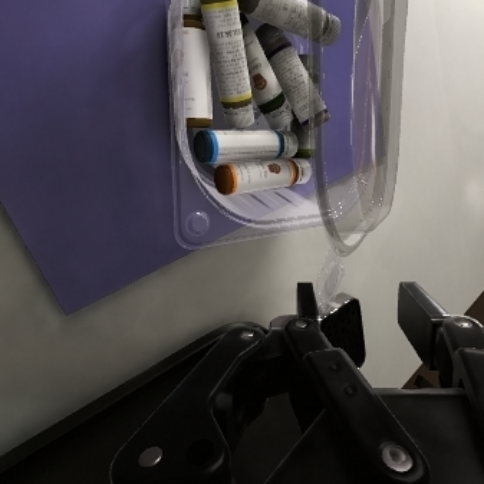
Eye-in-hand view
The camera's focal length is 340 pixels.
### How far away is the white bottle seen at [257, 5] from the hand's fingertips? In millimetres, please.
180 millimetres

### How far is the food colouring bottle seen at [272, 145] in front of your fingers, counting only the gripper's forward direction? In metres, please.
0.098 metres

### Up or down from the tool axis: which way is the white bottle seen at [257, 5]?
up

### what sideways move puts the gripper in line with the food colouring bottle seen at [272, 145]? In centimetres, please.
left by 4.4 centimetres

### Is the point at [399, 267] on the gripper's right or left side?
right

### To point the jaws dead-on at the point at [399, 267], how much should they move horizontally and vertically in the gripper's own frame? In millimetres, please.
right by 113 millimetres / down by 81 millimetres

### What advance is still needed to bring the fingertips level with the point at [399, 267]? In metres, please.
0.262 metres

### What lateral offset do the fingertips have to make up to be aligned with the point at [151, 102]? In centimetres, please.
left by 12.0 centimetres

